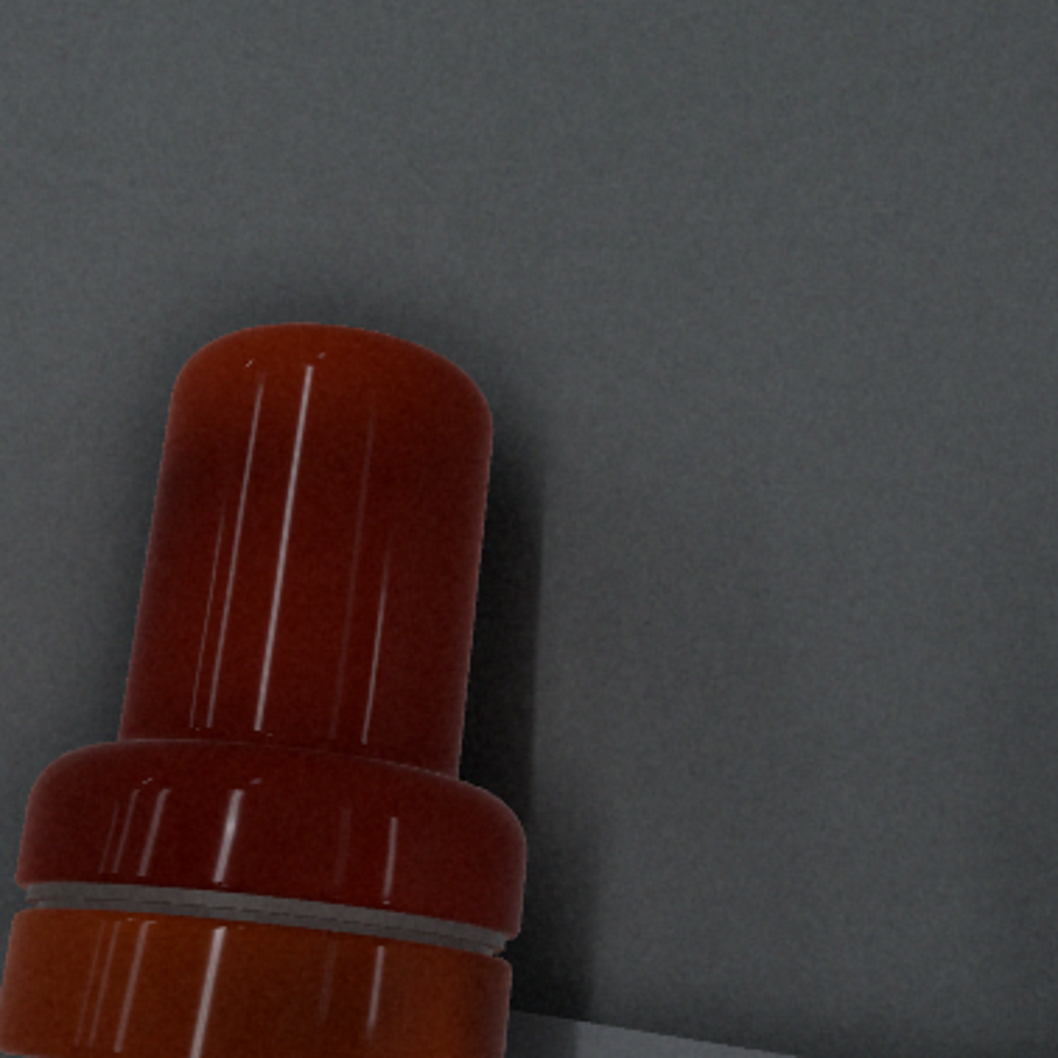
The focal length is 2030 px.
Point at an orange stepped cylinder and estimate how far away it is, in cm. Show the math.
Location: (320, 482)
Opposite edges: (265, 923), (329, 325)
Apparent size = √((329 − 265)² + (923 − 325)²) = 601 px
True size ≈ 3.0 cm
Distance from the camera = focal length × true size ÷ apparent size = 2030 × 3.0 ÷ 601 = 10.1 cm
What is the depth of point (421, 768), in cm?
10.0
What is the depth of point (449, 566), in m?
0.10
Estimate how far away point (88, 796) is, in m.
0.10
